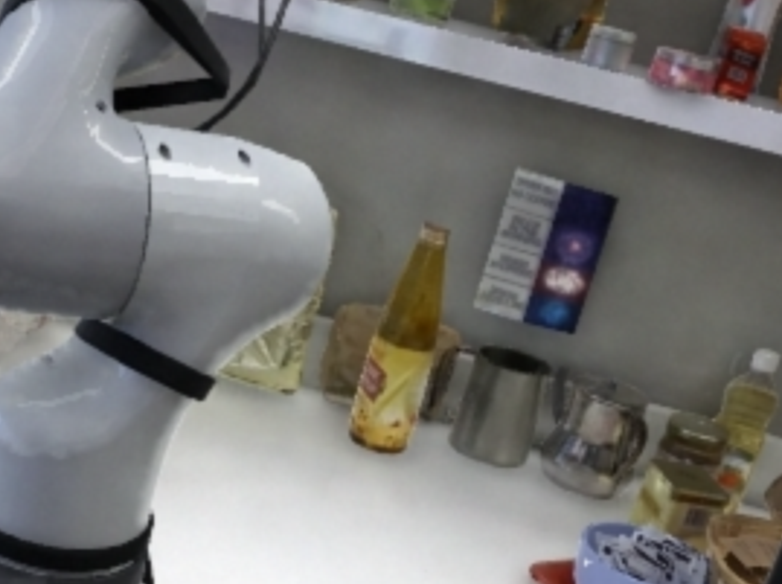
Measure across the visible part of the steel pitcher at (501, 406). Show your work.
Physical size ≈ 9.2 cm
Opposite edges: (462, 396), (537, 416)
Apparent size = √((537 - 462)² + (416 - 396)²) = 78 px
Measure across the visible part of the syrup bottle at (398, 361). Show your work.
Physical size ≈ 24.7 cm
Opposite edges: (374, 452), (429, 250)
Apparent size = √((429 - 374)² + (452 - 250)²) = 209 px
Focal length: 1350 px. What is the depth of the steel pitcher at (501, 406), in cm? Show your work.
Distance = focal length · physical size / apparent size = 1350 · 9.2 / 78 = 159.2 cm
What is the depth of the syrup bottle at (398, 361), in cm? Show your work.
Distance = focal length · physical size / apparent size = 1350 · 24.7 / 209 = 159.5 cm
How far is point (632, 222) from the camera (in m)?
1.64
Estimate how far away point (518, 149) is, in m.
1.63
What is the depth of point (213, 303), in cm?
72.0
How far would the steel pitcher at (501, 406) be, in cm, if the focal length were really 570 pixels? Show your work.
Distance = focal length · physical size / apparent size = 570 · 9.2 / 78 = 67.2 cm
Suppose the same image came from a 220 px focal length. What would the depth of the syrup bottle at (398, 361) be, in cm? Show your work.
Distance = focal length · physical size / apparent size = 220 · 24.7 / 209 = 26.0 cm
